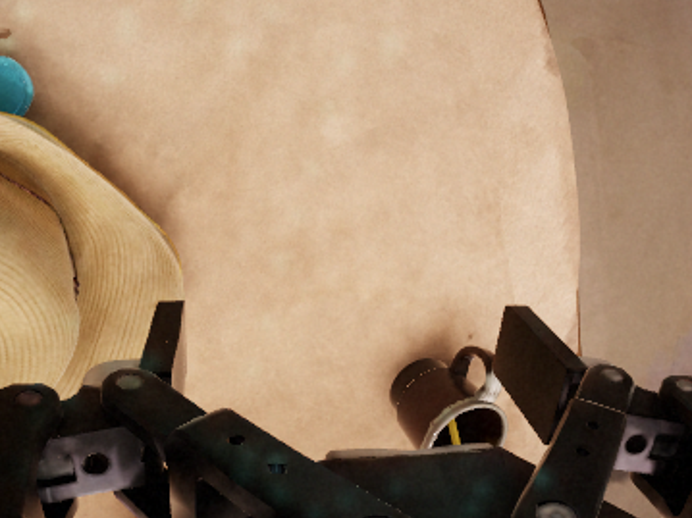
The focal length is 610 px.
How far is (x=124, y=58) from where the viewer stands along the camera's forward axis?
0.363m

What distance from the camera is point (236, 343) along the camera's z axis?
1.508 feet

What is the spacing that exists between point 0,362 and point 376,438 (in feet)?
1.143

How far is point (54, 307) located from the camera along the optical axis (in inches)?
11.64

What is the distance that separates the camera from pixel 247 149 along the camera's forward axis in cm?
41.4

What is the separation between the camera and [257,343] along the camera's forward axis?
0.466 m

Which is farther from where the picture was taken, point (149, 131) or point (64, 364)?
point (149, 131)

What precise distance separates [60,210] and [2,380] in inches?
5.11

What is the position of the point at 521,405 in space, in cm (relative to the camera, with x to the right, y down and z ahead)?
(4.6, 3.7, 15.3)

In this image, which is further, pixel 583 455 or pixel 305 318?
pixel 305 318

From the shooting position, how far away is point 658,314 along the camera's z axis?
178.9 centimetres

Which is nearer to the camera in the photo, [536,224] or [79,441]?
[79,441]

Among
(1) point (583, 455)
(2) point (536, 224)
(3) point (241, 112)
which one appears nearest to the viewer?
(1) point (583, 455)

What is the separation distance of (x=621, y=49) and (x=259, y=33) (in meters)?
1.341

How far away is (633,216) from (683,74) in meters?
0.437

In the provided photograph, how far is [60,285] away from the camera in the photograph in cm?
30.5

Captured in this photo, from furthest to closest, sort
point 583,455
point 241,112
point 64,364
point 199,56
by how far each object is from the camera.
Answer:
point 241,112, point 199,56, point 64,364, point 583,455

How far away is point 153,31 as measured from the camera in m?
0.363

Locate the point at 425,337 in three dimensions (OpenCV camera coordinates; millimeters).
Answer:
(68, 67, 520)

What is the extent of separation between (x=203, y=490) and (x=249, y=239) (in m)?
0.353

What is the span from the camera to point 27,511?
74 mm

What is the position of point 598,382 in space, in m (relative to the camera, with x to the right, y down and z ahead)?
(0.055, 0.025, 0.122)

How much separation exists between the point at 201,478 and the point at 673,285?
6.550 feet
